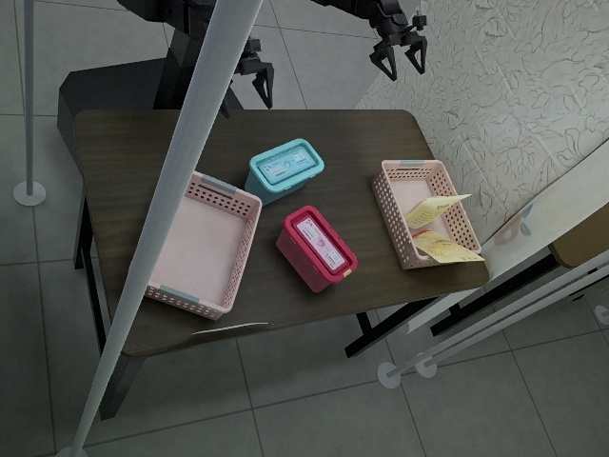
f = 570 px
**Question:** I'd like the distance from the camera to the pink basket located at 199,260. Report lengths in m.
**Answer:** 1.24 metres

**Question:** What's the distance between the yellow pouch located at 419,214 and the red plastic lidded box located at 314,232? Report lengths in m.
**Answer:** 0.33 metres

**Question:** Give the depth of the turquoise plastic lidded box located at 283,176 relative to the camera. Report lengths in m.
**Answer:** 1.32 metres

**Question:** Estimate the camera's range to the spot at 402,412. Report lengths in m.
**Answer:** 2.09 metres

